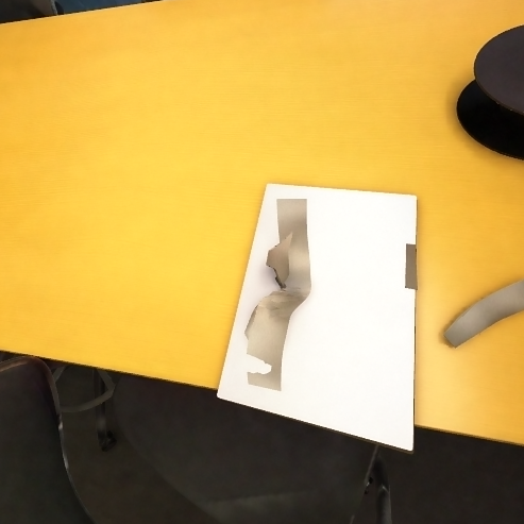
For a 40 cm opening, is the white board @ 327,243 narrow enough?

yes

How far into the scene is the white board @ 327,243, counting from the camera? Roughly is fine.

42 cm

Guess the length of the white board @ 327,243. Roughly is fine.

30 cm

